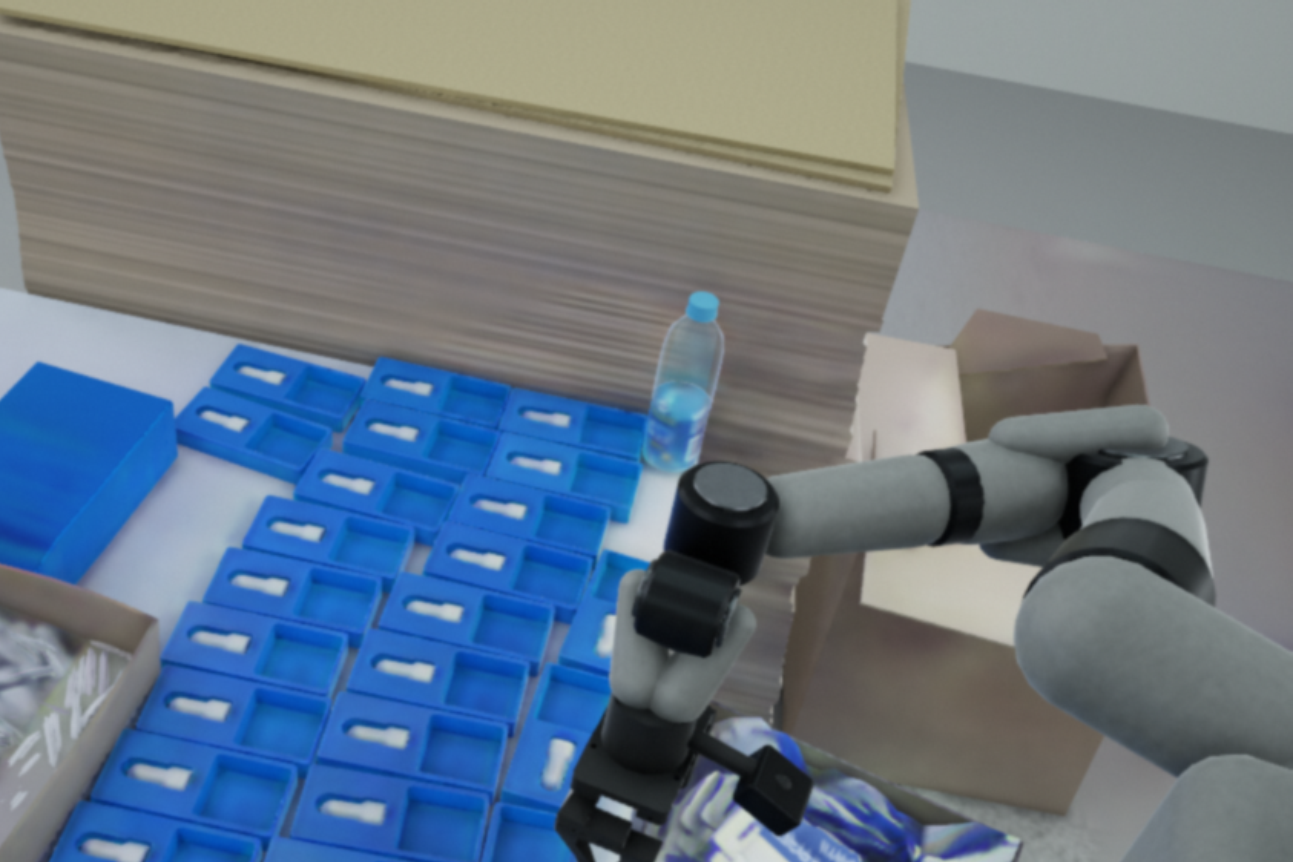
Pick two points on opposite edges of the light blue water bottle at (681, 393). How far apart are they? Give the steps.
Real size ≈ 6.7 cm
Edge pixels: (653, 387), (713, 401)
Size in pixels = √((713 - 653)² + (401 - 387)²) = 62 px
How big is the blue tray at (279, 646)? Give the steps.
Real size ≈ 16.5 cm
Edge pixels: (171, 634), (343, 662)
Size in pixels = √((343 - 171)² + (662 - 634)²) = 174 px
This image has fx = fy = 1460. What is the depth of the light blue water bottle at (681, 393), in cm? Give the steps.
Depth = focal length × real size / size in pixels = 1460 × 6.7 / 62 = 157.8 cm
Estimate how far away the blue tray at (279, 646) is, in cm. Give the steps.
Depth = focal length × real size / size in pixels = 1460 × 16.5 / 174 = 138.4 cm
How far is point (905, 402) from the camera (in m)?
2.130
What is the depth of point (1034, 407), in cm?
236.6
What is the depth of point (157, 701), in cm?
132.7
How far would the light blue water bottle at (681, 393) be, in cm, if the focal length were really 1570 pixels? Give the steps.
Depth = focal length × real size / size in pixels = 1570 × 6.7 / 62 = 169.7 cm
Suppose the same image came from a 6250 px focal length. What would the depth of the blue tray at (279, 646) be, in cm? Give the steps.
Depth = focal length × real size / size in pixels = 6250 × 16.5 / 174 = 592.7 cm
